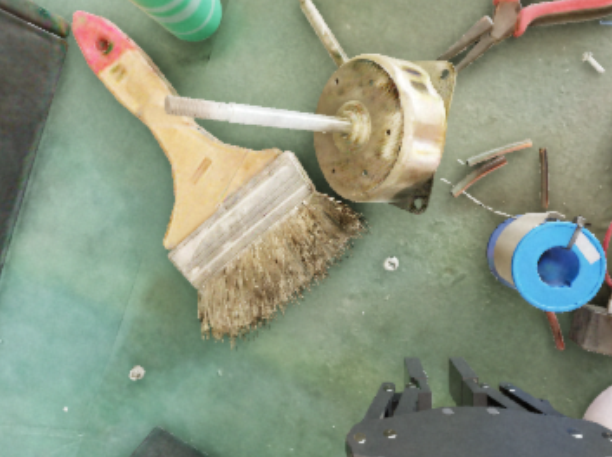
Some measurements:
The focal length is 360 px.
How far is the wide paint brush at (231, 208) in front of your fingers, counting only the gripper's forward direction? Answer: 4cm
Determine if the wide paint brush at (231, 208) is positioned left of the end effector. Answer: yep
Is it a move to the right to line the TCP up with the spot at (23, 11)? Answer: nope
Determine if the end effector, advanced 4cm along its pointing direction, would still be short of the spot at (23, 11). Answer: nope
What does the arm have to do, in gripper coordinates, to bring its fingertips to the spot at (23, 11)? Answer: left by 22cm / up by 19cm / forward by 2cm
